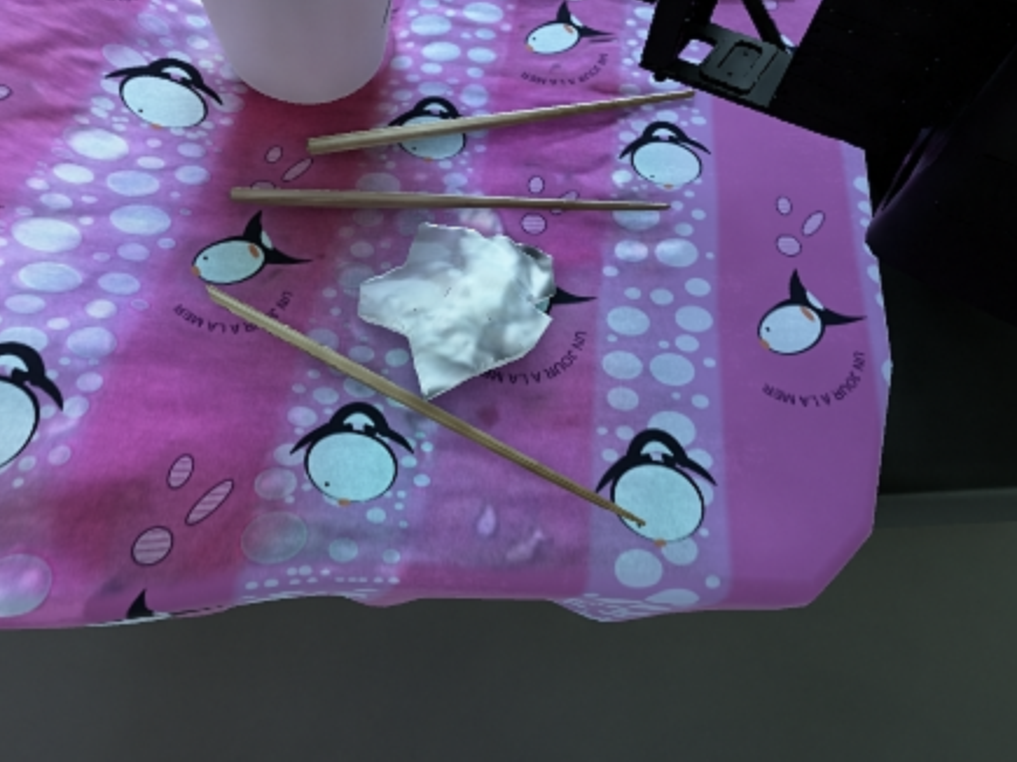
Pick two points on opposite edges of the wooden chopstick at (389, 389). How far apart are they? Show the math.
Actual size ≈ 22.9 cm
Edges: (208, 292), (642, 525)
Size in pixels = √((642 - 208)² + (525 - 292)²) = 493 px
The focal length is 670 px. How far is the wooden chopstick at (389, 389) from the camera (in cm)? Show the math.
Depth = focal length × actual size / size in pixels = 670 × 22.9 / 493 = 31.1 cm
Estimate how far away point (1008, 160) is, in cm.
16.0
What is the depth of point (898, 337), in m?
0.611
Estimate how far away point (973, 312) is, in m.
0.630
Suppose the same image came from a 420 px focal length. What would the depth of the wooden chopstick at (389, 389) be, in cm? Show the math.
Depth = focal length × actual size / size in pixels = 420 × 22.9 / 493 = 19.5 cm
